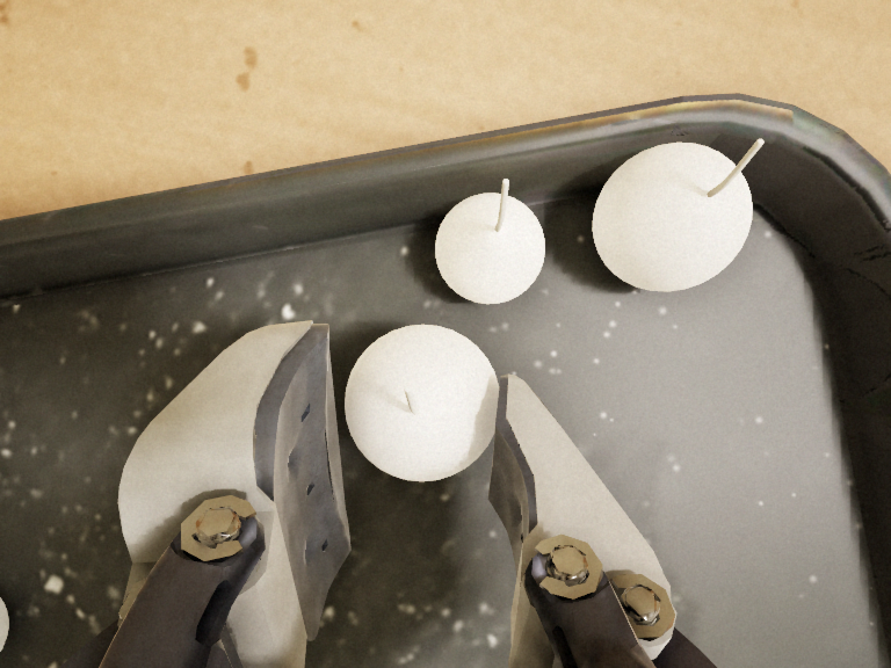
Measured along the approach axis, the fingertips are short of the white candle seen at (484,262) by 1.3 cm.
Centering the tool tip on the white candle seen at (484,262) calls for a sideways translation of 1.2 cm right.
